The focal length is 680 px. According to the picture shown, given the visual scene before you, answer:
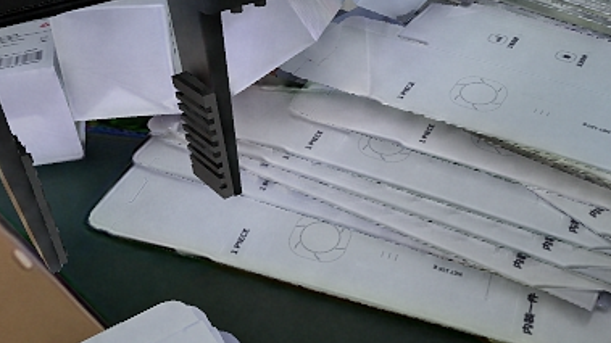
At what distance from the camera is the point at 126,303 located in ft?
1.07

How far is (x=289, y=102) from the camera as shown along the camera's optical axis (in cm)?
41.4

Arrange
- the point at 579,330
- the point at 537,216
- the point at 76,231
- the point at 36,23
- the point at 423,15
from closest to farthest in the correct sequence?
the point at 579,330
the point at 537,216
the point at 76,231
the point at 36,23
the point at 423,15

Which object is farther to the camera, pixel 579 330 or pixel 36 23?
pixel 36 23

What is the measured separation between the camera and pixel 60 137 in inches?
15.69

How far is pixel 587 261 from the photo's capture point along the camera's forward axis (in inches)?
12.59

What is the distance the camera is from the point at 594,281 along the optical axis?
12.37 inches

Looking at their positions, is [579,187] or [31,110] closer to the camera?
[579,187]

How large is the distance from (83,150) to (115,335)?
0.578ft

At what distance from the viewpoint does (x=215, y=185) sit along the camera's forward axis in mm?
236

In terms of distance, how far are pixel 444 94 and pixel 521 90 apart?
4.4 centimetres

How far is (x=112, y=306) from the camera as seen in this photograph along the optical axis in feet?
1.06

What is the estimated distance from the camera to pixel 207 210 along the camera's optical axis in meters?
0.37

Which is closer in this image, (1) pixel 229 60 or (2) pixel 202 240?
(2) pixel 202 240

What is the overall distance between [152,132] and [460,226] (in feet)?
0.62

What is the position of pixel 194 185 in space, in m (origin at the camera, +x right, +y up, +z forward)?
(-0.061, -0.008, 0.380)

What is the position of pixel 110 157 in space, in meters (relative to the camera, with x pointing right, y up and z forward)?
(-0.116, 0.008, 0.413)

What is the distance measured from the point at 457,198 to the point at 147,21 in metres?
0.19

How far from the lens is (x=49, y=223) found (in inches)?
7.98

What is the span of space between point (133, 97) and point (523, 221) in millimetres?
224

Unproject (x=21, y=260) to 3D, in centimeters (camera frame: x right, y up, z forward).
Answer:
(-13.9, -4.4, 34.2)

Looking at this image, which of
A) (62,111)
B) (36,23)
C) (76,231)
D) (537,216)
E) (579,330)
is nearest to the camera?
(579,330)

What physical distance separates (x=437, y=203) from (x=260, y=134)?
0.11 m
